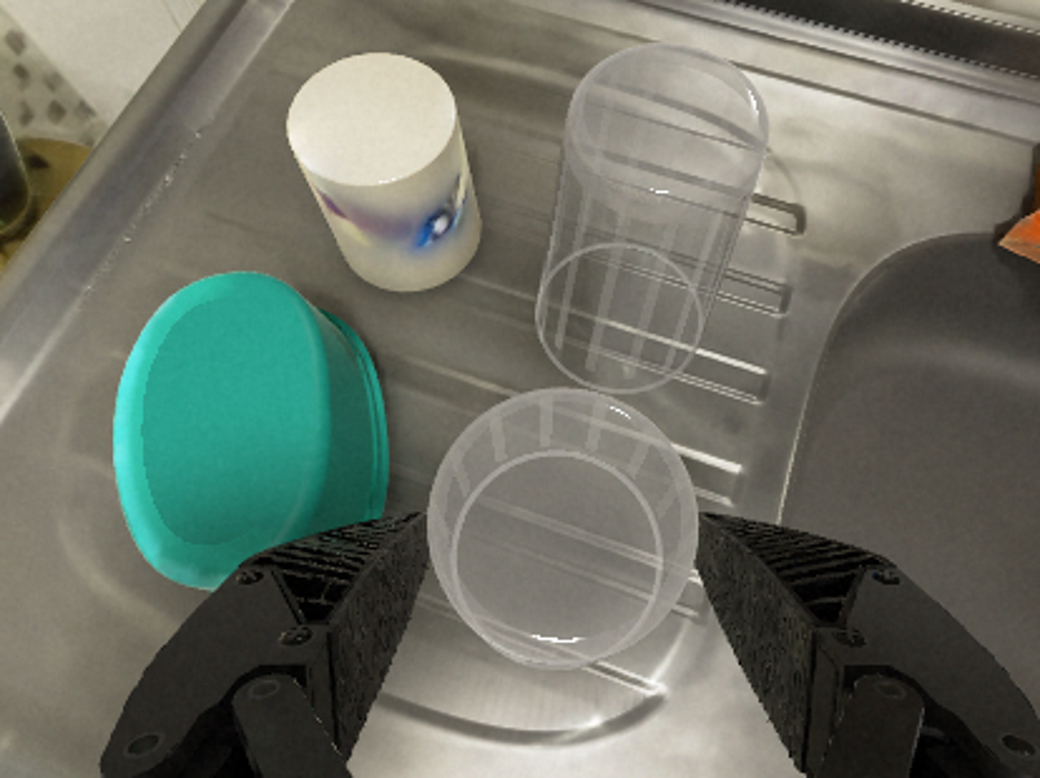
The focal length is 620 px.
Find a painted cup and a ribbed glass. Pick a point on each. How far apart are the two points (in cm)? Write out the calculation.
Painted cup: pixel (340, 119), depth ≈ 26.1 cm
Ribbed glass: pixel (566, 530), depth ≈ 13.9 cm
Gap in the image plane ≈ 17.3 cm
Depth gap = 26.1 - 13.9 = 12.2 cm
Straight-line distance = √(gap in the image plane² + depth gap²) = √(17.3² + 12.2²) = 21.2 cm
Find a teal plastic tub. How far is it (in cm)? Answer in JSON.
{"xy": [254, 427], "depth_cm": 23.6}
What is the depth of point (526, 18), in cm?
39.9
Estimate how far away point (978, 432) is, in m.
0.412
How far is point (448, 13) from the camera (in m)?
0.400
